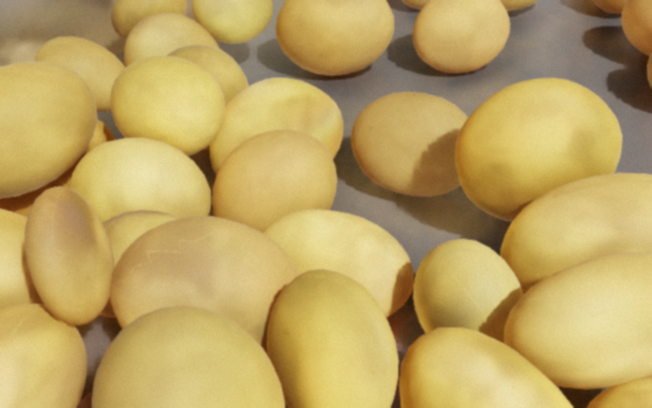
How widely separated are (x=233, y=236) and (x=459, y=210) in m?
0.09

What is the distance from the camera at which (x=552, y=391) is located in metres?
0.14

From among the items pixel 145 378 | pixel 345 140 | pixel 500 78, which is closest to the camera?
pixel 145 378

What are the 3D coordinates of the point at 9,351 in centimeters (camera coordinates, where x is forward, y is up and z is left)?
(16.1, -3.2, 6.9)

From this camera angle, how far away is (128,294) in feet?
0.58

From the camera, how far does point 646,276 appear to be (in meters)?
0.14

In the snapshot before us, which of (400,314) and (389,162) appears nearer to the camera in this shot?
(400,314)

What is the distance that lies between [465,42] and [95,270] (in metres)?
0.18

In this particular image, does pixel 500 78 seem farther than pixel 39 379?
Yes

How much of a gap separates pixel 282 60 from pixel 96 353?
0.567 feet

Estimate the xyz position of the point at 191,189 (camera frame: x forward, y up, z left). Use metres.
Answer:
(0.210, 0.004, 0.039)

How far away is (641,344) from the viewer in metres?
0.14

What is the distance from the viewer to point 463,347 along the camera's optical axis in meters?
0.15

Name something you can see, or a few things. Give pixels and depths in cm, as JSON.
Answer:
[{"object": "potato", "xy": [50, 241], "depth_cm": 16.5}]

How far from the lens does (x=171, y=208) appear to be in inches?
8.21

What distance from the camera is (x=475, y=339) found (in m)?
0.15

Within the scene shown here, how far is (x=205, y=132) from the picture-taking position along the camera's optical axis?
22.5cm

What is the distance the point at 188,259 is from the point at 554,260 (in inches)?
3.42
